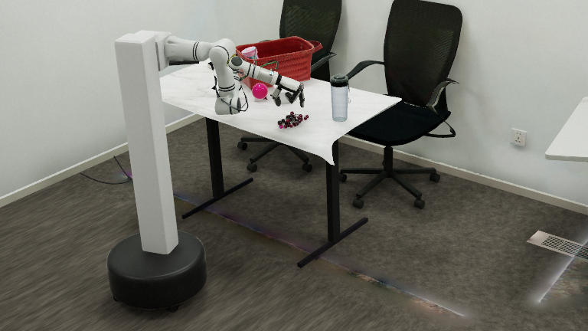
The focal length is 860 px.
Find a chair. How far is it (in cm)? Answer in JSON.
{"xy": [409, 43], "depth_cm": 477.0}
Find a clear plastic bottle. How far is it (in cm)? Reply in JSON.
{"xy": [338, 97], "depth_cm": 386.2}
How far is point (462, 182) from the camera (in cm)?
490.5
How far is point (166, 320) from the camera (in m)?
3.83
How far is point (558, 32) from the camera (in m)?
4.26
